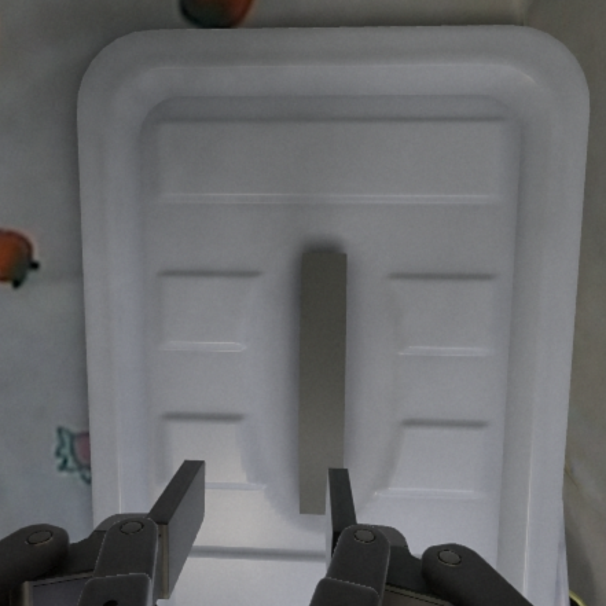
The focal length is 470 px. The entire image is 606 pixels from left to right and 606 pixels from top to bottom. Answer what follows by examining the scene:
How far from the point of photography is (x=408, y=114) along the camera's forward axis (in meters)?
0.226

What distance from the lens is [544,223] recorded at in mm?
216

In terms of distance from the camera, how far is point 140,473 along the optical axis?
0.247m

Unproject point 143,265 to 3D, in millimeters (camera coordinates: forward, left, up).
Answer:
(241, 82, 19)

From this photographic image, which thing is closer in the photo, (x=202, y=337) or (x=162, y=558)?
(x=162, y=558)

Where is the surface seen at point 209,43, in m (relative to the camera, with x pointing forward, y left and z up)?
(0.221, 0.043, 0.121)

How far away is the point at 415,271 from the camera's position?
0.761 ft

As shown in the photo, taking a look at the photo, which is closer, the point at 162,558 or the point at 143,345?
the point at 162,558

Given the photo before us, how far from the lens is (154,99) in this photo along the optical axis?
232mm

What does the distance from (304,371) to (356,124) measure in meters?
0.121

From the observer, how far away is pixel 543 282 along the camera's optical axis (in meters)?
0.218

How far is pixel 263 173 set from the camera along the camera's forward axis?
9.07 inches

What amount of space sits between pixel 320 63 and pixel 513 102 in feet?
0.302

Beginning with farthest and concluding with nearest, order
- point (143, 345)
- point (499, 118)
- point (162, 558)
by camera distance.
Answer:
1. point (143, 345)
2. point (499, 118)
3. point (162, 558)

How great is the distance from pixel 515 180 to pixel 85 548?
0.740 feet

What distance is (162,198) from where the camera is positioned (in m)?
0.236

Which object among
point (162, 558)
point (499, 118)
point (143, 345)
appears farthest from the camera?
point (143, 345)

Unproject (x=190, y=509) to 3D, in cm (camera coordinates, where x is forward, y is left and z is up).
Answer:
(13.6, 3.3, -6.0)

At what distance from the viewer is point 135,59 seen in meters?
0.224

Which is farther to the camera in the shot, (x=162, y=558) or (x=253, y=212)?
(x=253, y=212)

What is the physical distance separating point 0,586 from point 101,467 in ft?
0.525

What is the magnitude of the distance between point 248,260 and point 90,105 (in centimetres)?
10.4

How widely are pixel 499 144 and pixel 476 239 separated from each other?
45 mm
